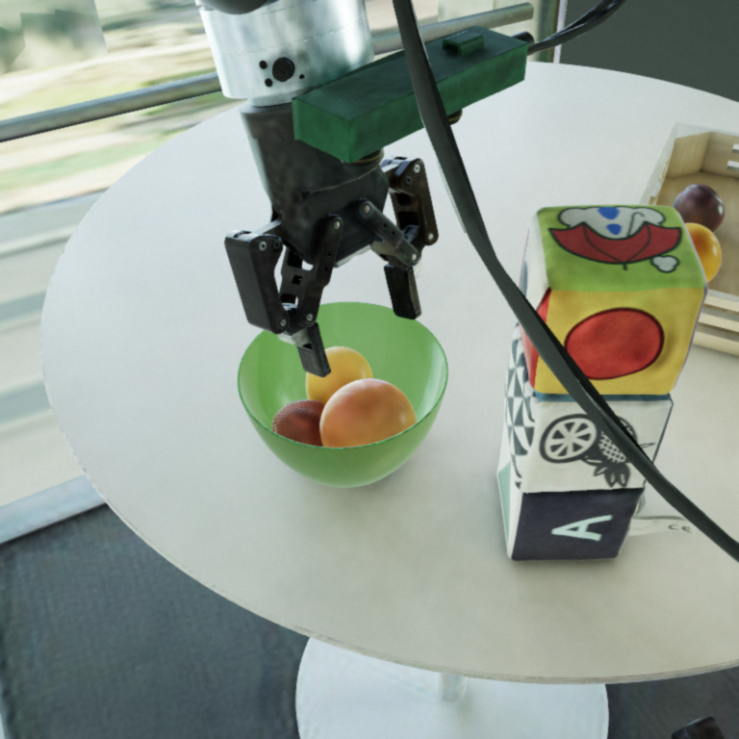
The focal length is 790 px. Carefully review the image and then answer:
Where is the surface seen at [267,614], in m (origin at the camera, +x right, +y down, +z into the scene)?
(-0.068, 0.163, 0.530)

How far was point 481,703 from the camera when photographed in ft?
5.04

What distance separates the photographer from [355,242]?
48.8cm

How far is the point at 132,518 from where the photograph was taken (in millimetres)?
590

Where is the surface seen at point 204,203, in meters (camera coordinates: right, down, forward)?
(-0.186, -0.187, 0.897)

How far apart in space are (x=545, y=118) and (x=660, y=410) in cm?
66.7

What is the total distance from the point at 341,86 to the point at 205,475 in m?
0.34

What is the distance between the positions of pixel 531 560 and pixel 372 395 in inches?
6.24

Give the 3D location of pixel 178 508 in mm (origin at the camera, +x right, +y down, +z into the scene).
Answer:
(-143, 104, 595)

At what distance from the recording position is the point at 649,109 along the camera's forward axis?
3.362 feet

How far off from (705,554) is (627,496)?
0.10 m

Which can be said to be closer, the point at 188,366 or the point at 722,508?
the point at 722,508

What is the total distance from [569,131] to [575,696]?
1.09 meters

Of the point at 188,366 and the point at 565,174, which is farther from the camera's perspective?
the point at 565,174

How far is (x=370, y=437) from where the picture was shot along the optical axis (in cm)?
54.7

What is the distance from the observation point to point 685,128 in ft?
2.87

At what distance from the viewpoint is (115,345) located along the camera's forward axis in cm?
72.8

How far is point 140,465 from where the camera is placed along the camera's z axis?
2.053 ft

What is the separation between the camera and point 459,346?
2.338 feet

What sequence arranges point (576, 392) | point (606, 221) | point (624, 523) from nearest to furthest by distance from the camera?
point (576, 392) → point (606, 221) → point (624, 523)

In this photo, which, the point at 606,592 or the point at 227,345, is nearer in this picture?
the point at 606,592

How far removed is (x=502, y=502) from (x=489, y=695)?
43.90 inches

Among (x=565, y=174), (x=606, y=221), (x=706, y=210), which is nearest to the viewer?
(x=606, y=221)
